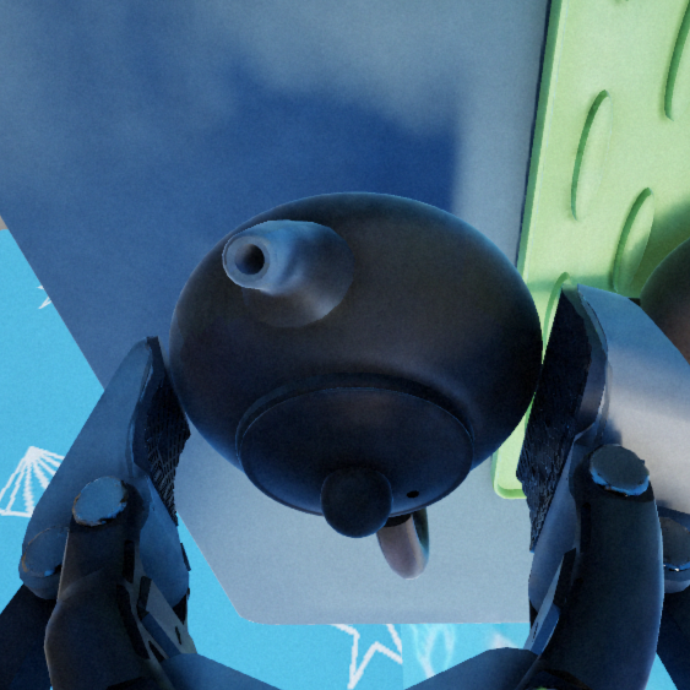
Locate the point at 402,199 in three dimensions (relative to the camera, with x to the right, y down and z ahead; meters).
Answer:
(0.011, -0.028, 0.102)

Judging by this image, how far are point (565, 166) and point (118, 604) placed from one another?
159 millimetres

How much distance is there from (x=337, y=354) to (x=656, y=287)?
130mm

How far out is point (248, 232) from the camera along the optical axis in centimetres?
7.2

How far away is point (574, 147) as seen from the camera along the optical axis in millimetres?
158

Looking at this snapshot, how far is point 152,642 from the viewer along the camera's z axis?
0.240ft

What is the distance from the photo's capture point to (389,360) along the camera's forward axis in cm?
9.4

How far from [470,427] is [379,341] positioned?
26mm

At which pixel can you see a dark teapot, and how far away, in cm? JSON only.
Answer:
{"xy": [419, 302], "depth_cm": 9.3}

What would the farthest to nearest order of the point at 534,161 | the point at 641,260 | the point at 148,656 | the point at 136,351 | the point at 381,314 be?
1. the point at 641,260
2. the point at 534,161
3. the point at 136,351
4. the point at 381,314
5. the point at 148,656

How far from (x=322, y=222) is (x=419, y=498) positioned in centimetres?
5.9

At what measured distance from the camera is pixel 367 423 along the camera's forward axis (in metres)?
0.096

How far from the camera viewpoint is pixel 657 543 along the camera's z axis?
6.9 cm

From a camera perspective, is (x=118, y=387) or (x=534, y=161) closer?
(x=118, y=387)

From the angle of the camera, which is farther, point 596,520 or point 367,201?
point 367,201

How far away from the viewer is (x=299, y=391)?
0.095m

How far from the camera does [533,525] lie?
124 mm

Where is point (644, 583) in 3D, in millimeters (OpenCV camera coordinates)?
(34, 27, 65)
